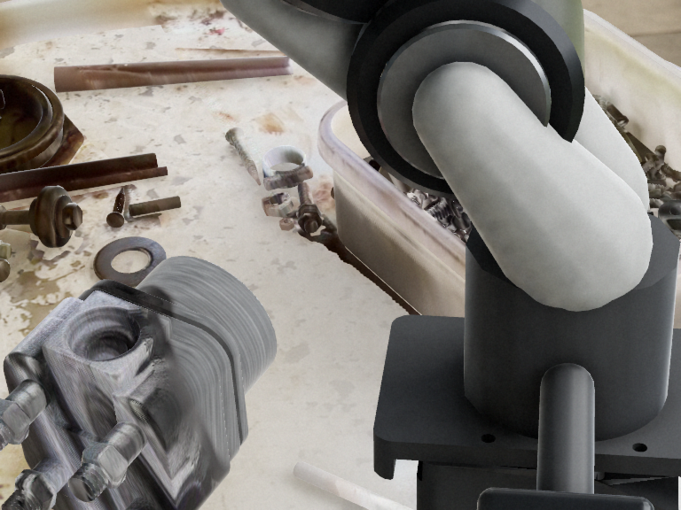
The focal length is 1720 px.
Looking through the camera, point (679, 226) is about 26.2 in away.
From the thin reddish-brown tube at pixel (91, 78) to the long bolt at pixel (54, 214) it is 4.3 in.
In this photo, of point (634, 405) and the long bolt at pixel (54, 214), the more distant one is the long bolt at pixel (54, 214).
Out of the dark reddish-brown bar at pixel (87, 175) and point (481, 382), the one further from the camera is the dark reddish-brown bar at pixel (87, 175).
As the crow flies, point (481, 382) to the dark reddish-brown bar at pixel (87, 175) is 12.1 in.
